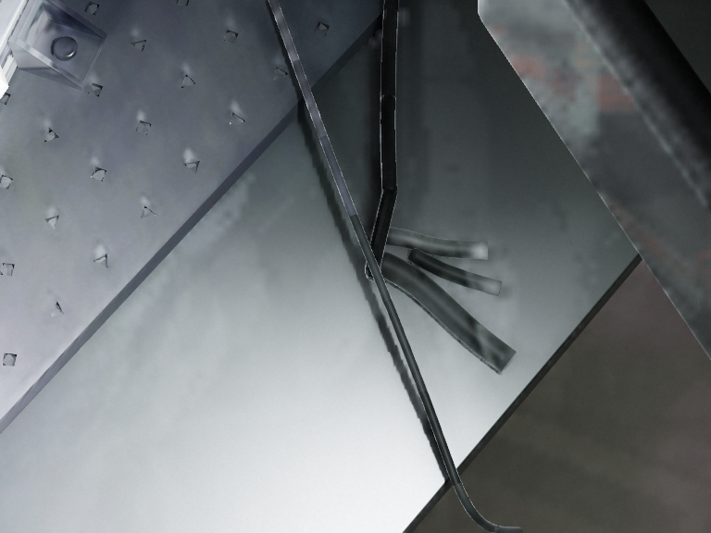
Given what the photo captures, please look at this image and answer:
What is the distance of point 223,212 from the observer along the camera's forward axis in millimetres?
795

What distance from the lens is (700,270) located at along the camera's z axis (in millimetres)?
452

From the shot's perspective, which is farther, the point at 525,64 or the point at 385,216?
the point at 385,216

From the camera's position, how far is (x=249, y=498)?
2.473 ft

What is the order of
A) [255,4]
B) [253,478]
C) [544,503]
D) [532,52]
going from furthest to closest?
[544,503] → [255,4] → [253,478] → [532,52]

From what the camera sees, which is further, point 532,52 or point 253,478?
point 253,478

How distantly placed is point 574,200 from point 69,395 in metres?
0.206

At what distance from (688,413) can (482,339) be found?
3.385 ft

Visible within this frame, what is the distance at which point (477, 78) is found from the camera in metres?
0.813

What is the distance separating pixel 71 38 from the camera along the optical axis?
0.803 metres

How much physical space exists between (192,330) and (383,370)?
0.243ft

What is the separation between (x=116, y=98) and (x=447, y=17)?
0.136 meters

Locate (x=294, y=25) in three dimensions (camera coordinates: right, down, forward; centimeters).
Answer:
(-2.4, -9.5, 81.0)

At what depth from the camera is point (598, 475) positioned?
1743mm

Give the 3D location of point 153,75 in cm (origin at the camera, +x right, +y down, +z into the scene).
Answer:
(-7.9, -7.4, 80.4)

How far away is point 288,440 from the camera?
0.761m

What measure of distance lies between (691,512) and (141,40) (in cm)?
103.4

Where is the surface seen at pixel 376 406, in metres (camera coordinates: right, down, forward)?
(0.008, 0.052, 0.765)

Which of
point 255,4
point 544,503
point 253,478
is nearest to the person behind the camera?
point 253,478

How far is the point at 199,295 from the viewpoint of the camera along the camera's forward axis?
78.3cm

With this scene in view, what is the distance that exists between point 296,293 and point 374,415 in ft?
0.185

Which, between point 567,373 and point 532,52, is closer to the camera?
point 532,52

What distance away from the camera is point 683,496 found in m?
1.736
